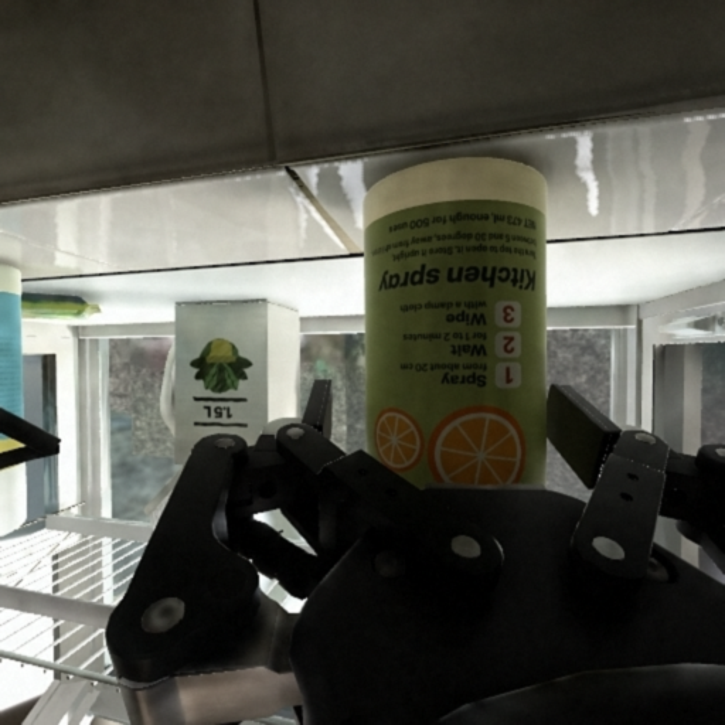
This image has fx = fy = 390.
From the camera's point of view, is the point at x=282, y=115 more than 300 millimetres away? No
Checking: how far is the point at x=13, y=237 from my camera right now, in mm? Approximately 205 millimetres.
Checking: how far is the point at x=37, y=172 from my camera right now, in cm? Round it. That's 16 centimetres.
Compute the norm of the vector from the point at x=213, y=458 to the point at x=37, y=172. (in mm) Roughly 149 millimetres in a straight line.
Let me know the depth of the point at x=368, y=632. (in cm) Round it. 6 centimetres or so.
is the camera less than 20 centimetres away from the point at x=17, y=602 No
